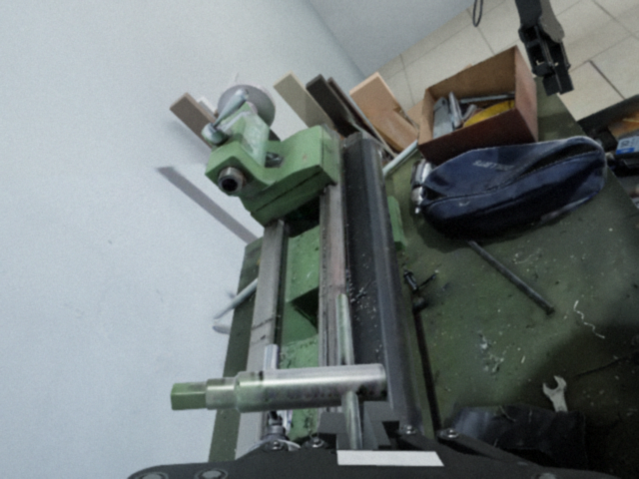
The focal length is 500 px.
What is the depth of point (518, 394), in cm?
50.5
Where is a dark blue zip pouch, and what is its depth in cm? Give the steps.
Location: (509, 189)
Edge pixels: (419, 203), (606, 178)
Span in pixels = sqrt((606 - 419)^2 + (203 - 178)^2) = 189 px
Actual span ≈ 23.1 cm
Distance from the camera = focal length * actual span / span in pixels = 500 * 23.1 / 189 = 61.1 cm
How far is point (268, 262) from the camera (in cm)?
62.0
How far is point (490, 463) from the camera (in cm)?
9.6
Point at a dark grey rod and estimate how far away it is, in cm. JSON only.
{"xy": [504, 268], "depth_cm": 60.0}
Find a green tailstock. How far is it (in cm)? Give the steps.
Location: (309, 168)
Edge pixels: (208, 123), (323, 192)
Span in pixels = sqrt((323 - 208)^2 + (192 - 123)^2) = 134 px
Actual span ≈ 16.4 cm
Distance from the camera = focal length * actual span / span in pixels = 500 * 16.4 / 134 = 61.2 cm
